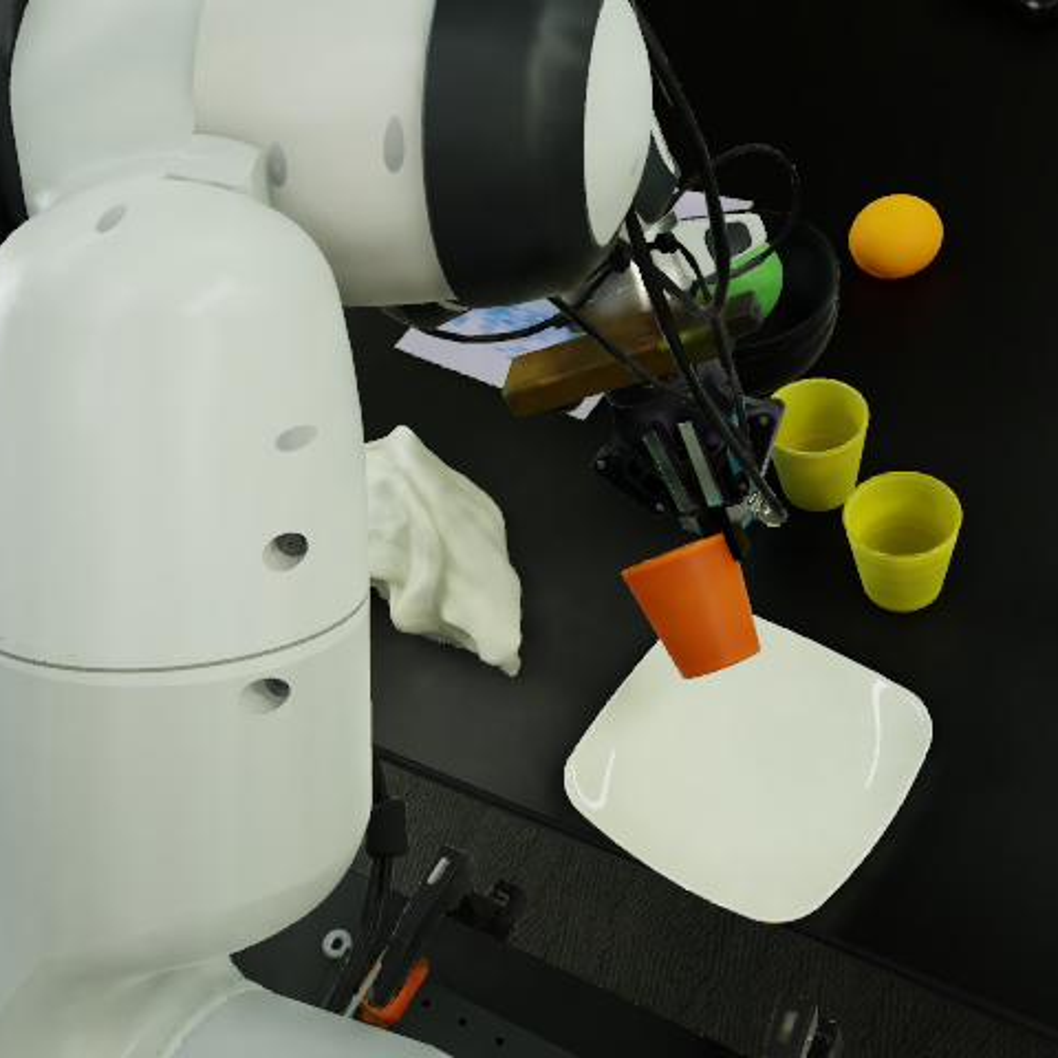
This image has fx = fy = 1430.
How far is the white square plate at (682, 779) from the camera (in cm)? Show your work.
Physical size ≈ 20.9 cm
Opposite edges: (621, 684), (879, 839)
Size in pixels = sqrt((879 - 621)^2 + (839 - 684)^2) = 301 px
Depth = focal length * physical size / size in pixels = 1430 * 20.9 / 301 = 99.3 cm
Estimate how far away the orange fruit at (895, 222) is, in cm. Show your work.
Physical size ≈ 7.2 cm
Opposite edges: (895, 193), (895, 277)
Size in pixels = 277 - 193 = 84 px
Depth = focal length * physical size / size in pixels = 1430 * 7.2 / 84 = 122.6 cm
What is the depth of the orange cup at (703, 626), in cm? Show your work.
Physical size ≈ 8.3 cm
Opposite edges: (673, 551), (721, 669)
Size in pixels = sqrt((721 - 673)^2 + (669 - 551)^2) = 127 px
Depth = focal length * physical size / size in pixels = 1430 * 8.3 / 127 = 93.5 cm
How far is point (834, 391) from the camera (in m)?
1.095
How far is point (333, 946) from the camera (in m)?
0.892
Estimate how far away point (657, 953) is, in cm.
168.6
